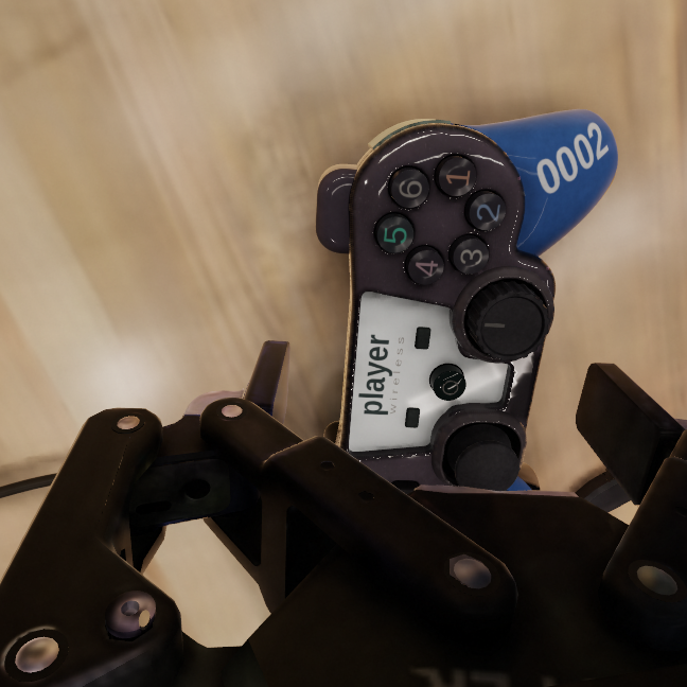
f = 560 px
From the lens, the black cable at pixel (x=21, y=487) is about 19.5 cm away.
Between the point at (x=682, y=144) and the point at (x=587, y=446), the one more in the foreground is the point at (x=682, y=144).
Depth-wise, of the point at (x=650, y=418) and the point at (x=362, y=648), the nearer is the point at (x=362, y=648).
The point at (x=668, y=310) has a depth from the camera of 21.0 cm.
Seen from the camera, the point at (x=393, y=47) lies at a depth of 16.3 cm.
The point at (x=180, y=316) has a depth from the camera of 18.9 cm.
Straight-line distance, the black cable at pixel (x=21, y=487) to the point at (x=587, y=446): 21.5 cm.
